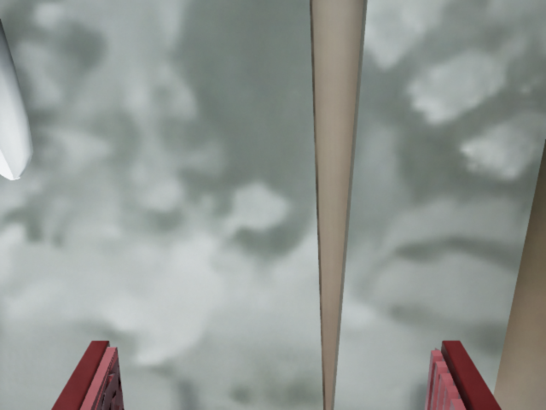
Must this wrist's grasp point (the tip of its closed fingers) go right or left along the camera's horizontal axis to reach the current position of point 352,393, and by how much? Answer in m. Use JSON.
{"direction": "right", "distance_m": 0.025}

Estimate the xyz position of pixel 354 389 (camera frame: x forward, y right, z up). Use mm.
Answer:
(198, 26, -59)

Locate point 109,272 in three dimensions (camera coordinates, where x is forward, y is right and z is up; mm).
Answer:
(179, -48, -20)

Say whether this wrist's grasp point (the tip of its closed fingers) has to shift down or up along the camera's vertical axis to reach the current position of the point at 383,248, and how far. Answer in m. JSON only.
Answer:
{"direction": "up", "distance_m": 0.027}

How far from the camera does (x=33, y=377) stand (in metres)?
0.192

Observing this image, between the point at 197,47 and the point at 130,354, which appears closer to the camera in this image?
the point at 197,47

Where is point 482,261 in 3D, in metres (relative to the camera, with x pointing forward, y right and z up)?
(0.182, 0.062, -0.017)

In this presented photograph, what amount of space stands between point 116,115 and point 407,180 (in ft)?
0.266

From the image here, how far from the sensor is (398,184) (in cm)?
17.2

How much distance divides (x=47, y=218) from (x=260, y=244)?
0.060 metres

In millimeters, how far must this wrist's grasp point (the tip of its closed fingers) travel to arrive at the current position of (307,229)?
52

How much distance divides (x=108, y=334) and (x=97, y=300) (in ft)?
0.040

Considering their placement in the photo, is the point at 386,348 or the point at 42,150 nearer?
the point at 42,150

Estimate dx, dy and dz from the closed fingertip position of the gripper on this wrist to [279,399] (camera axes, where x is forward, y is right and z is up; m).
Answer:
(0.061, 0.001, -0.023)

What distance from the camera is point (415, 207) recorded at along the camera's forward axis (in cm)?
17.5

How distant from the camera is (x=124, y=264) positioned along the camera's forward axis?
17.8cm

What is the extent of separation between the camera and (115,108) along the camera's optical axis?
16.1cm

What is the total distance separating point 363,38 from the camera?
15.8cm

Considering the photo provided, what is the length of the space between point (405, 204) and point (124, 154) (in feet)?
0.260

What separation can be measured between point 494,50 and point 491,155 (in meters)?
0.028

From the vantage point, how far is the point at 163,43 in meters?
0.155

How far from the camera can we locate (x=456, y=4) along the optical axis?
6.07 inches

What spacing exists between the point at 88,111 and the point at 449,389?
11.0 centimetres

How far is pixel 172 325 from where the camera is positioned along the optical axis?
18.7 centimetres
